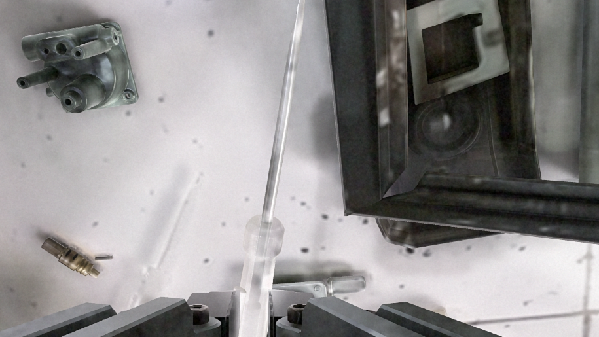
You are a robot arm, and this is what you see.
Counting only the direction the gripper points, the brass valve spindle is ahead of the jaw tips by 10.8 cm.
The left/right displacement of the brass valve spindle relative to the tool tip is 10.8 cm left.
